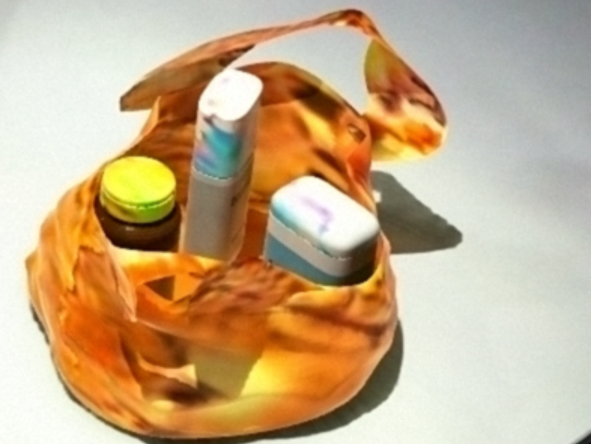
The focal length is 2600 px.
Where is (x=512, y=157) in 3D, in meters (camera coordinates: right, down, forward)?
(0.133, -0.040, 1.598)

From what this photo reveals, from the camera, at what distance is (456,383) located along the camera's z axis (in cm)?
143.4

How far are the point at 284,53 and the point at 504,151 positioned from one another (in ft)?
0.523

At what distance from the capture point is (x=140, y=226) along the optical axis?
136.4cm

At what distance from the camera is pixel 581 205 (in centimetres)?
156.9

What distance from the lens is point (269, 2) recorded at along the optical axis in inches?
66.93

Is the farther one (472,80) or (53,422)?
(472,80)

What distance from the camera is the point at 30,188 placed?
152.4 centimetres

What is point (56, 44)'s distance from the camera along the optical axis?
64.49 inches

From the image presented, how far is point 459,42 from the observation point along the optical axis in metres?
1.688

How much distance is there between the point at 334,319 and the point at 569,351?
0.170m

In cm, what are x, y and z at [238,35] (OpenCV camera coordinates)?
(-3.2, -10.6, 147.0)

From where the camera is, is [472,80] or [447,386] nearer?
[447,386]

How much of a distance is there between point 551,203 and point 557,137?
0.067 metres

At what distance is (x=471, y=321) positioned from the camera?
4.840ft

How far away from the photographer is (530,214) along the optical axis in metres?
1.557

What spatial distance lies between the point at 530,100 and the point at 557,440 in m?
0.309

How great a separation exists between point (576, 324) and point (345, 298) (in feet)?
0.605

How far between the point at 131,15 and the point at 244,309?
386mm

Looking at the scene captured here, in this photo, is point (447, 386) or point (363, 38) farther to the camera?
point (363, 38)

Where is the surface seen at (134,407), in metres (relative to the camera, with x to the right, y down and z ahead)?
(-0.084, 0.096, 1.356)

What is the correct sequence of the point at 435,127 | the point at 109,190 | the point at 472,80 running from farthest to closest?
the point at 472,80 → the point at 435,127 → the point at 109,190

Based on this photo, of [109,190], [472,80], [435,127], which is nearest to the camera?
[109,190]
